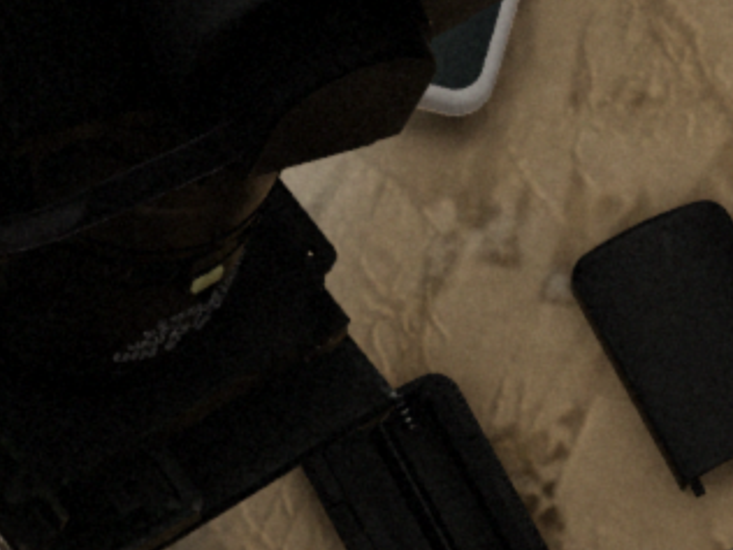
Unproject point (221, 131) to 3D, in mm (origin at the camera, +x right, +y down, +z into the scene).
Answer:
(-25, -25, 1184)

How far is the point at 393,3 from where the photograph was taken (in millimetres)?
1169

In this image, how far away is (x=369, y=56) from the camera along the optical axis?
1164mm

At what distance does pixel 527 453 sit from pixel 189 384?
168 millimetres

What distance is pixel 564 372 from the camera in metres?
1.478

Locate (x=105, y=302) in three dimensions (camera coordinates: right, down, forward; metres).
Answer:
(-0.049, 0.005, 1.279)

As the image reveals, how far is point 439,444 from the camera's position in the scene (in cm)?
146.7

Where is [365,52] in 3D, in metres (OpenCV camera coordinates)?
(0.000, -0.038, 1.164)

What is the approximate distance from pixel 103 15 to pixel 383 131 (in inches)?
2.17

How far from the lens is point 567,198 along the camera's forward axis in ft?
4.894

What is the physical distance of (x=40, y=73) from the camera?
1.199 meters

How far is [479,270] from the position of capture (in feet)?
4.873

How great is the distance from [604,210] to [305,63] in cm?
33.3

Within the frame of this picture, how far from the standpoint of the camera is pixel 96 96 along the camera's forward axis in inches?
47.26

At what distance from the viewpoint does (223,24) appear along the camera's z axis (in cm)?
116.0
